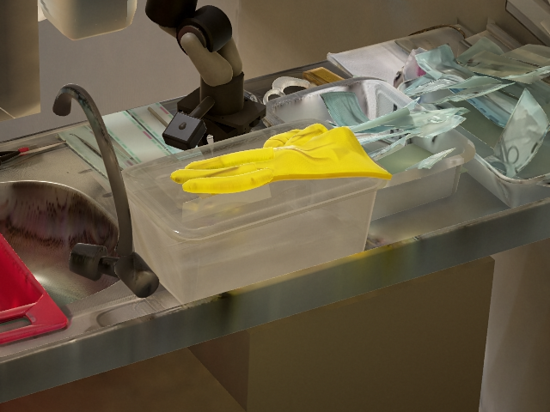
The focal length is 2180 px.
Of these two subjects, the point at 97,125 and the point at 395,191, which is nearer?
the point at 97,125

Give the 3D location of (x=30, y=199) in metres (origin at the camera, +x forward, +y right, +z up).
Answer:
(2.883, -0.324, 0.009)

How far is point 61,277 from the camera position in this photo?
2.887m

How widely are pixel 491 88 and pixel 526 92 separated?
0.173 ft

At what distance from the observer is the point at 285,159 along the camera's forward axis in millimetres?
2606

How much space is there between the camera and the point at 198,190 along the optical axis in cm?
257.0

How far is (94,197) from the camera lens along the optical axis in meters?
2.844

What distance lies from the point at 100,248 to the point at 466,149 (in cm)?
55.1

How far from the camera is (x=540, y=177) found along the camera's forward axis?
2810 mm

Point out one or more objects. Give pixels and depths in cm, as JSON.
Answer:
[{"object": "yellow rubber gloves", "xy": [301, 147], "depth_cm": 267.1}, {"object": "pouch", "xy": [431, 63], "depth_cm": 303.2}, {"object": "black tap", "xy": [132, 273], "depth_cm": 251.8}, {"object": "white cheek retractor", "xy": [291, 81], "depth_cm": 310.8}]

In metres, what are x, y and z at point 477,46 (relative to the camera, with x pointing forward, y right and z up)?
(3.082, 0.286, 0.226)

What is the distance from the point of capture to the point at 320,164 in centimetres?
263.3

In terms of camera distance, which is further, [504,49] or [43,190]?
[504,49]

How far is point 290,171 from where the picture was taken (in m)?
2.594

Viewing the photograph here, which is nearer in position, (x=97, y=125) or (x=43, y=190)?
(x=97, y=125)

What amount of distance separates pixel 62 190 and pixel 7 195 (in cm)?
7.4

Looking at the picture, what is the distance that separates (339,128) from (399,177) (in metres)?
0.119

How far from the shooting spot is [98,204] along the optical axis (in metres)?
2.832
